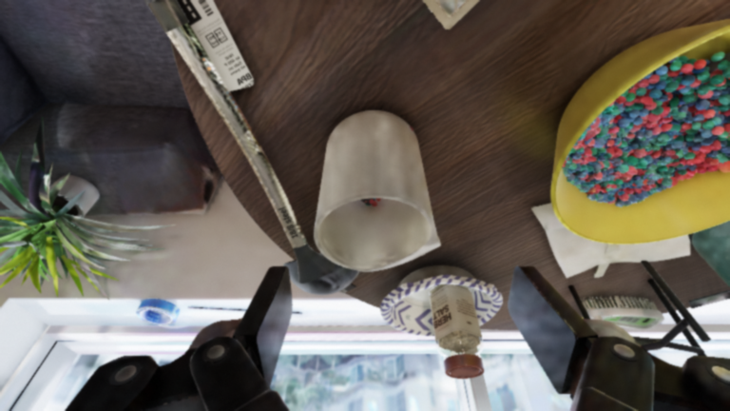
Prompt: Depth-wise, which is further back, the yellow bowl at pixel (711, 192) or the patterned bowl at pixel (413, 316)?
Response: I'd go with the patterned bowl.

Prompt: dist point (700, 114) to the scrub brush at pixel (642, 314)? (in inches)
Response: Roughly 12.4 inches in a straight line.

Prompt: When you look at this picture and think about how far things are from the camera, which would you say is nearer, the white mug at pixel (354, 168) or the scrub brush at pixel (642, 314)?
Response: The white mug sits closer.

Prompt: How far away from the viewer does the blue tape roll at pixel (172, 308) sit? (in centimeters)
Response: 85.3 centimeters, roughly.

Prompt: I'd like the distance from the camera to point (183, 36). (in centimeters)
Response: About 21.2 centimeters.

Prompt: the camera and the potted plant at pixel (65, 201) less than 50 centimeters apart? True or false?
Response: False

